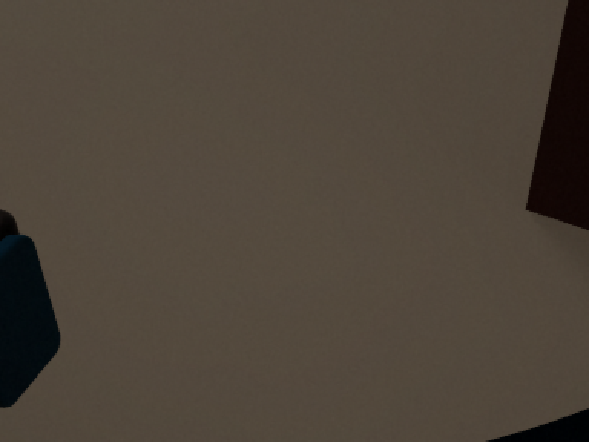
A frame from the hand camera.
(1) How far away does pixel 36,358 sit from the point where this was shot (centimetres)?
Solution: 13.5
(2) Camera distance of pixel 17,258 (centimetres)?
Solution: 13.1
(3) Under 6.5cm from the camera, pixel 11,244?
Solution: no
